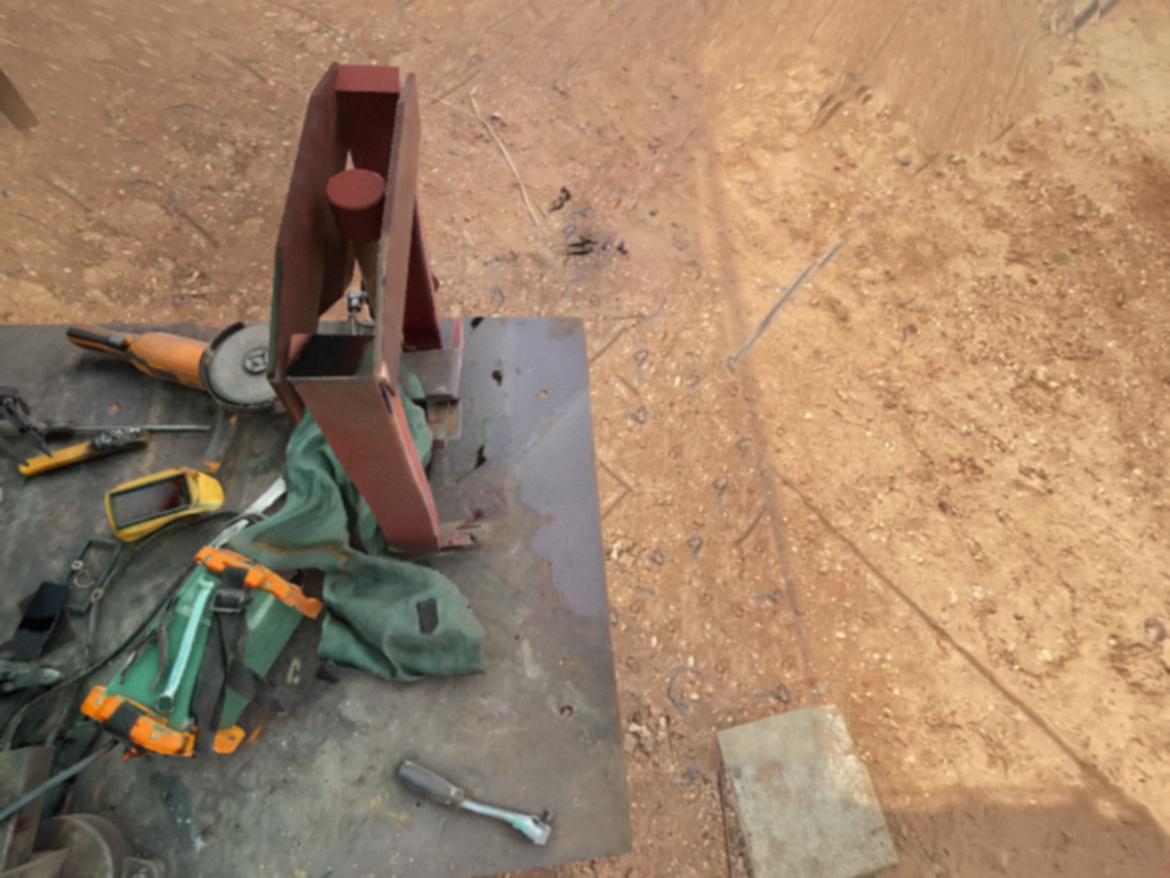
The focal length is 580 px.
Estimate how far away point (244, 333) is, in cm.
111.0
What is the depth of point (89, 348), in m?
1.16
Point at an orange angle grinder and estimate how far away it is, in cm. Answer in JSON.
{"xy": [204, 369], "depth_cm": 108.1}
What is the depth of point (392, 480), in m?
0.78
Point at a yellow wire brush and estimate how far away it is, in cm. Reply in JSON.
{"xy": [121, 436], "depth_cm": 109.5}
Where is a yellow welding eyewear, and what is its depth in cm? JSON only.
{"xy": [125, 505], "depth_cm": 98.8}
